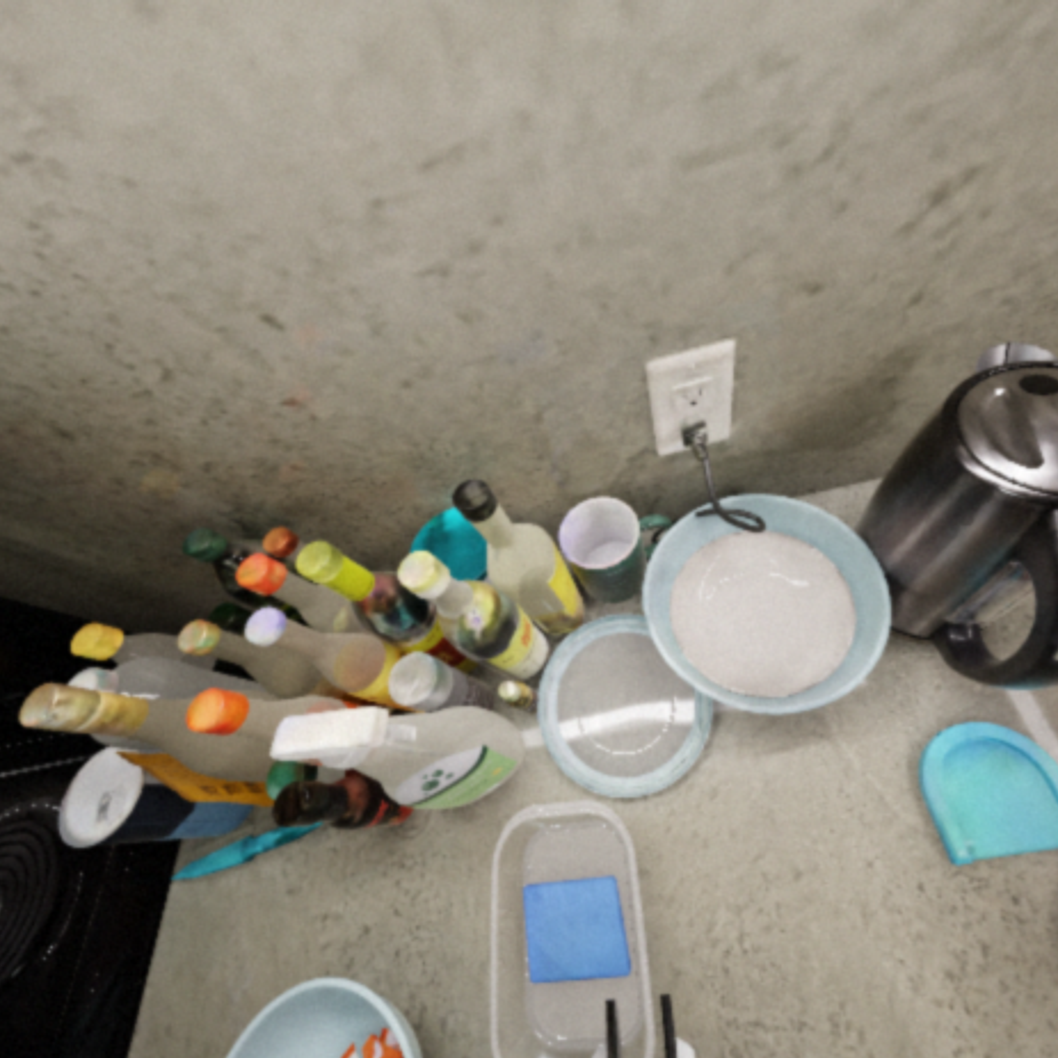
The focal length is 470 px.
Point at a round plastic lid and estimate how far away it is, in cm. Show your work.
Location: (597, 727)
Opposite edges: (561, 644), (675, 781)
Apparent span = √((675 - 561)² + (781 - 644)²) = 178 px
True span ≈ 18.7 cm
Depth = focal length × true span / apparent span = 470 × 18.7 / 178 = 49.4 cm
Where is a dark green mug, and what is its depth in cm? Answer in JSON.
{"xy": [606, 567], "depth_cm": 48.3}
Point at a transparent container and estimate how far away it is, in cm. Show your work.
Location: (565, 1036)
Opposite edges: (491, 948), (646, 948)
Apparent span = 646 - 491 = 155 px
True span ≈ 12.9 cm
Depth = focal length × true span / apparent span = 470 × 12.9 / 155 = 39.1 cm
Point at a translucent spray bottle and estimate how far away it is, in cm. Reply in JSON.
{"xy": [487, 755], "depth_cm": 42.6}
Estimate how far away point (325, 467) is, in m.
0.437
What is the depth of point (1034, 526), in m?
0.301
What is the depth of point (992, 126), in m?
0.270
